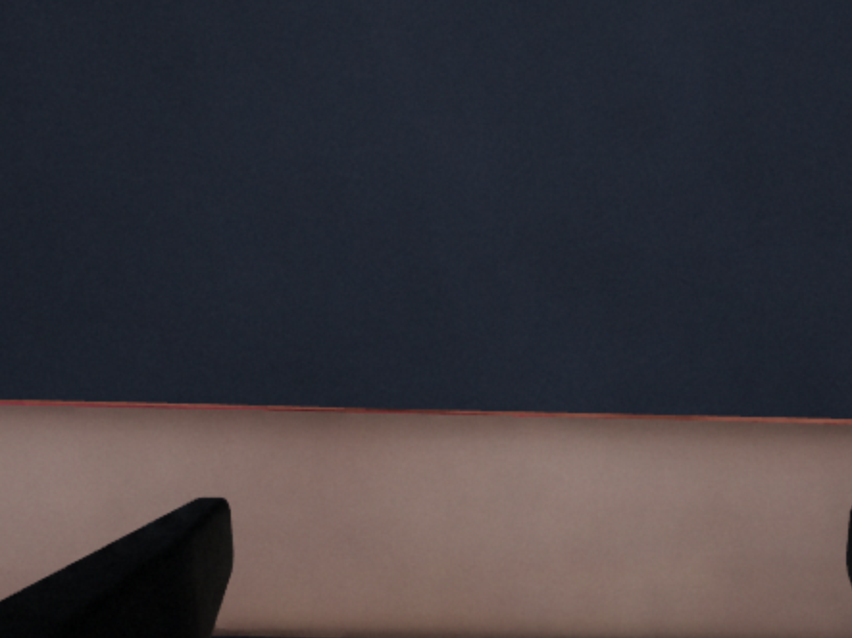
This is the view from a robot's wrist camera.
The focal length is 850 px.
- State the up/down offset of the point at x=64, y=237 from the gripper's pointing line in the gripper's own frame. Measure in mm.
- Nudge it 27mm up.
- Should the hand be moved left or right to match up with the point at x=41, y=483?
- Left, judging by the image.
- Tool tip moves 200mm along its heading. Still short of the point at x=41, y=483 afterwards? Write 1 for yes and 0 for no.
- 0
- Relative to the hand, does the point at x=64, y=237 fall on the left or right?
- Pretty sure it's left.
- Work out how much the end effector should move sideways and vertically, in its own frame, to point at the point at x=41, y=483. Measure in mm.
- The gripper should go 105mm left and 27mm down.
